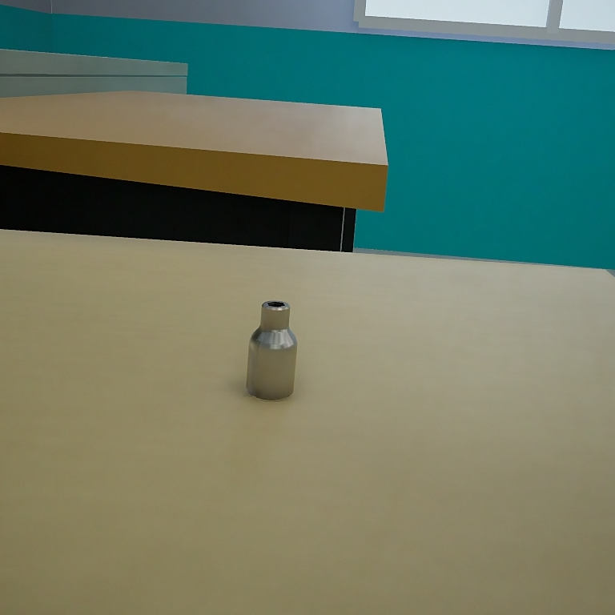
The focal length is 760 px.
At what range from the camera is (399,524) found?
0.459 ft

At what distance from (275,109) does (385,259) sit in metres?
1.193

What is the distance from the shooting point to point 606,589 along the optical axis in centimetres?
12.5

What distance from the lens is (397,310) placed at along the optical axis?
26.7 cm

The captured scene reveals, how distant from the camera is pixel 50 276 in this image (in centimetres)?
27.9

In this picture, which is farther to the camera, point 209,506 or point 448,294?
point 448,294

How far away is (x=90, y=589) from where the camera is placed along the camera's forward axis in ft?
0.384

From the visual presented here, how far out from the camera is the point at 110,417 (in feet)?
0.569

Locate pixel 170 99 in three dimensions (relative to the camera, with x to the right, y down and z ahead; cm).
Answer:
(-28.0, -42.6, 156.6)

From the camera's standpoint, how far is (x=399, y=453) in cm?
16.6

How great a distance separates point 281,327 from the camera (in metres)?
0.185

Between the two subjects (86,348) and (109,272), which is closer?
(86,348)

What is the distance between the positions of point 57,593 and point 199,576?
0.022 metres

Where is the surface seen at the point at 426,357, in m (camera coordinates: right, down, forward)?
(0.035, 0.015, 0.224)

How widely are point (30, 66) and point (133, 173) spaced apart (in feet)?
2.700

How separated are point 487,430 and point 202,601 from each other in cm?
8.8

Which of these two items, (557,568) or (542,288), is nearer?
(557,568)

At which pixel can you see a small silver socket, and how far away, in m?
(278,382), 0.186 m
